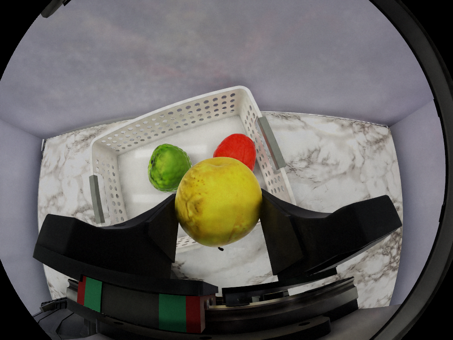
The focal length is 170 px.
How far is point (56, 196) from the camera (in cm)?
28.3
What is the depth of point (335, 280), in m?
0.254
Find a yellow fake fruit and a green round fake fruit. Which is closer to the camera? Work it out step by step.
Yellow fake fruit: at (214, 190), depth ≈ 10.7 cm
Green round fake fruit: at (168, 160), depth ≈ 22.8 cm
Comparison: 10.7 < 22.8
Answer: yellow fake fruit
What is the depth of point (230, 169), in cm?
11.7
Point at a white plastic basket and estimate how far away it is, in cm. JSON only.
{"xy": [198, 148], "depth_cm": 30.4}
